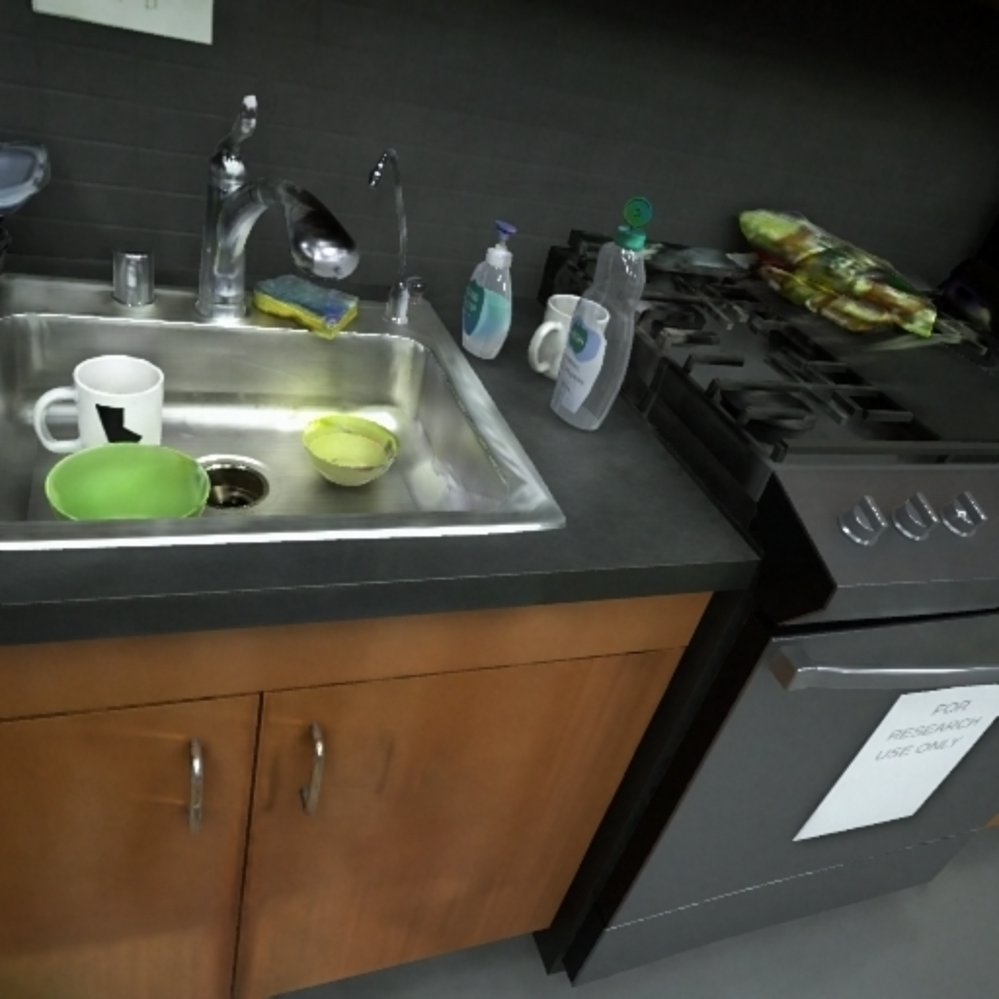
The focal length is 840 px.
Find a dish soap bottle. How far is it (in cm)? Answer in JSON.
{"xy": [619, 279], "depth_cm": 87.0}
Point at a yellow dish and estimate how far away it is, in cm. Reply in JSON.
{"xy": [348, 436], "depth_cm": 104.5}
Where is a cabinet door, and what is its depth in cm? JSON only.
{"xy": [350, 820], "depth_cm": 91.0}
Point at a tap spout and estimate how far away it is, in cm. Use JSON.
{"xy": [315, 252], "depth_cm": 73.1}
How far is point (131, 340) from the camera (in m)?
0.948
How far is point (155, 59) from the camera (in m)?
0.935
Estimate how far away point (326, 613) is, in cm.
67.7
